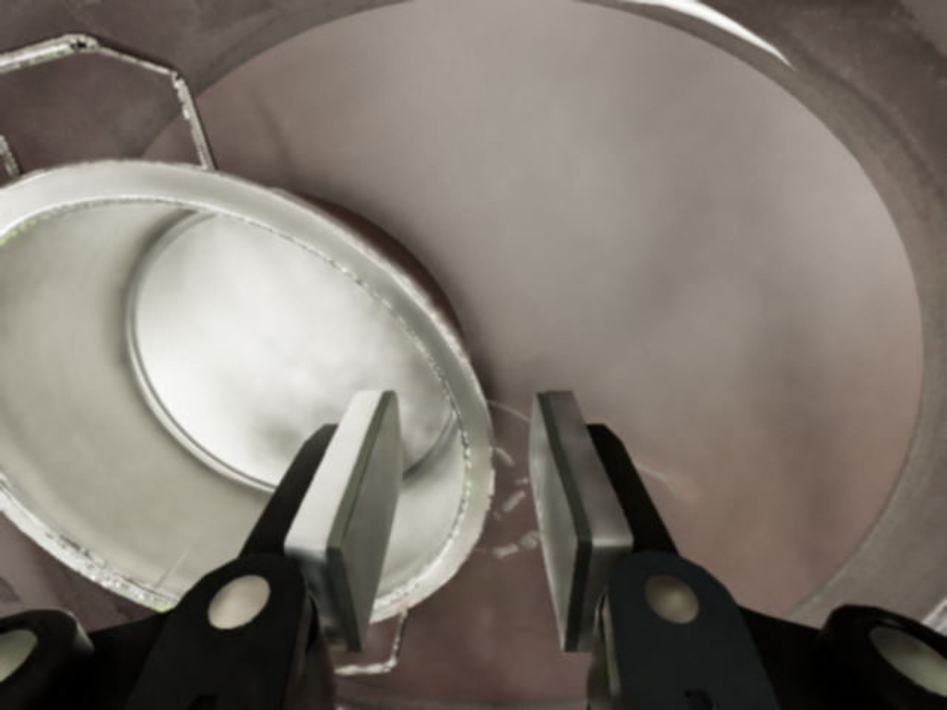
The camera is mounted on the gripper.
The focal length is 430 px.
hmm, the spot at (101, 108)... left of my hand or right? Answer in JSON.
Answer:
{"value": "left"}
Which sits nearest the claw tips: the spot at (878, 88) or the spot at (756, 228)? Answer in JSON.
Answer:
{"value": "spot at (756, 228)"}
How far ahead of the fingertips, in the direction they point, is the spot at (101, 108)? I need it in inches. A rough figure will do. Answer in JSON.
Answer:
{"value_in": 1}
